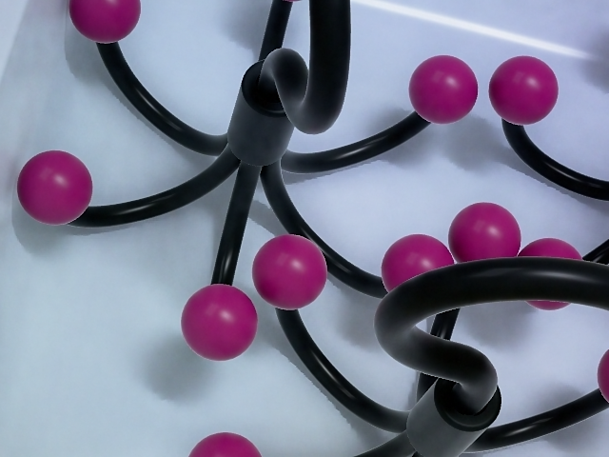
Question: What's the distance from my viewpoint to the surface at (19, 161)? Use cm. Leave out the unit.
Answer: 39.2

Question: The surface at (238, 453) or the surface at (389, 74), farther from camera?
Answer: surface at (389, 74)

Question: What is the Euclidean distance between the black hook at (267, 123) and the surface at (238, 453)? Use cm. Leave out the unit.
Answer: 8.3

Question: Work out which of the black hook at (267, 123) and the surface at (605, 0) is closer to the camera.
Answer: black hook at (267, 123)

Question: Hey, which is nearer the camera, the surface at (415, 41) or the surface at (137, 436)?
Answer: surface at (137, 436)

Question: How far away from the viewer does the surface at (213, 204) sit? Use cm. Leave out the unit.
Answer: 43.3

